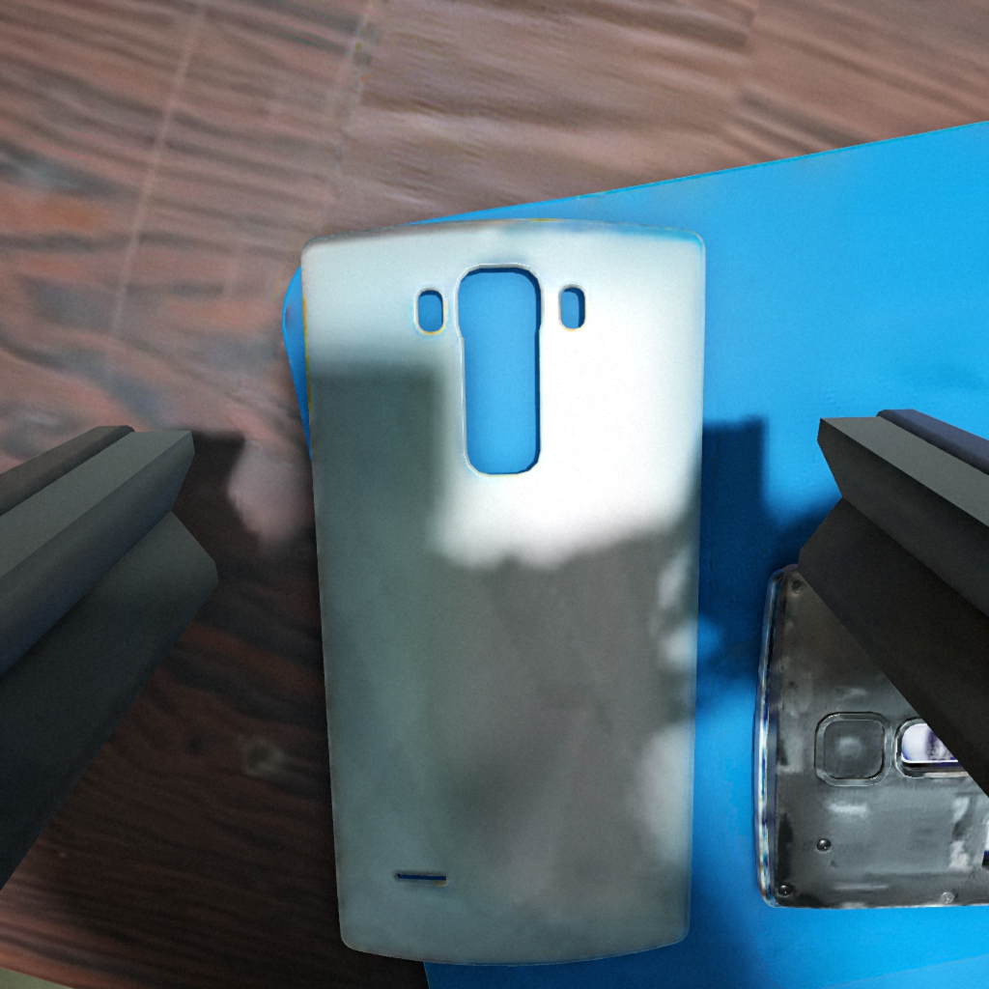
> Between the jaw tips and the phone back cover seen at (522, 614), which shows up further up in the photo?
The jaw tips.
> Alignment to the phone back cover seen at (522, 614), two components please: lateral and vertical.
0.4 cm right, 3.2 cm down.
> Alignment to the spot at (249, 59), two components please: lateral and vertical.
4.3 cm left, 5.9 cm up.
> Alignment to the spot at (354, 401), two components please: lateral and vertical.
2.6 cm left, 0.4 cm up.
